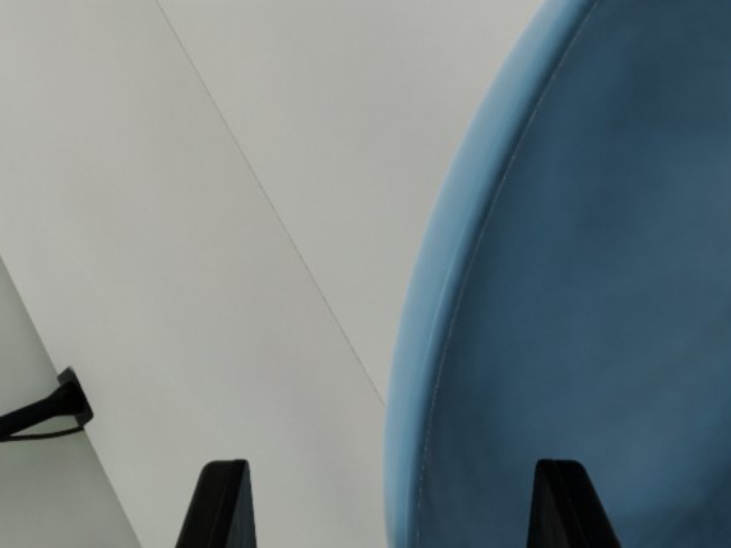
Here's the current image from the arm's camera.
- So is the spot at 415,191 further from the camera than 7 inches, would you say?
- yes
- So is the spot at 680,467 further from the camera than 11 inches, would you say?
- no
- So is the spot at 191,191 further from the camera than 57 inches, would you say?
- no
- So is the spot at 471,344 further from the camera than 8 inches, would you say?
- no
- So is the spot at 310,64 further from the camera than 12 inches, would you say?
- yes
